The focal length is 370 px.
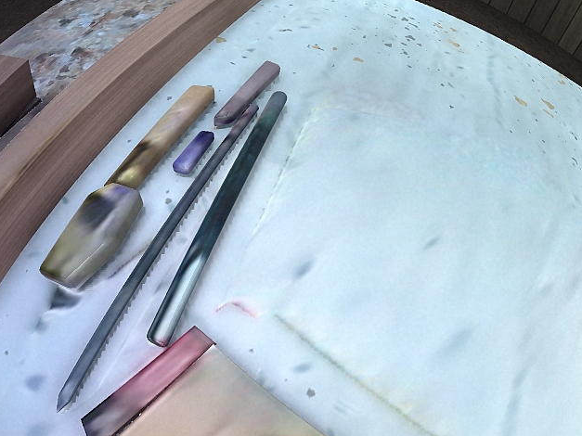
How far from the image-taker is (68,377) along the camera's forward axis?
0.165 meters

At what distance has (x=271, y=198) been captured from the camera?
24.4 centimetres

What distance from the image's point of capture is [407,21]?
1.367 ft

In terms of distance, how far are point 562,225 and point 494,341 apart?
0.148m

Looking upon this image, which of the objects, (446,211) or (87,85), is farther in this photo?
(446,211)

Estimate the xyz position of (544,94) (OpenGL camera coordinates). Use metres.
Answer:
(0.335, 0.161, -0.389)

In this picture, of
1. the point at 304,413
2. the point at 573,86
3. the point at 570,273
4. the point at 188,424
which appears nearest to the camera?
the point at 188,424

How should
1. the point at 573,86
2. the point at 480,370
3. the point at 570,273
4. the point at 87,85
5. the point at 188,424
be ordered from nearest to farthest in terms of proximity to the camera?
the point at 188,424 → the point at 480,370 → the point at 87,85 → the point at 570,273 → the point at 573,86

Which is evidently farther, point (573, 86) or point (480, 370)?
point (573, 86)

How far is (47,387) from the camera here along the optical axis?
0.159 meters

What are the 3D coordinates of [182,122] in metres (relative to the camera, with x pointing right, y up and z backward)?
(-0.077, 0.068, -0.249)

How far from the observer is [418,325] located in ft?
0.688

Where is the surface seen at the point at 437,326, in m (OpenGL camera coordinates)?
(0.091, -0.067, -0.211)

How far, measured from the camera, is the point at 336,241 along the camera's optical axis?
0.764ft

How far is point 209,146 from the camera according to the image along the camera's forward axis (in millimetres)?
256

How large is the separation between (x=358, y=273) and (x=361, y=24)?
0.314m

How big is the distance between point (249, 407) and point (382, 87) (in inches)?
11.44

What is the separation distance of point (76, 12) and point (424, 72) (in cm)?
41.8

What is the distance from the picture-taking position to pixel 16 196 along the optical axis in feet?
0.577

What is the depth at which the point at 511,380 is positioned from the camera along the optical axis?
195 mm

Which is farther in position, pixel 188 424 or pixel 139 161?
pixel 139 161

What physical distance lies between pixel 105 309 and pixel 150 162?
10.0 centimetres

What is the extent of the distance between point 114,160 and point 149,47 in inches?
3.55
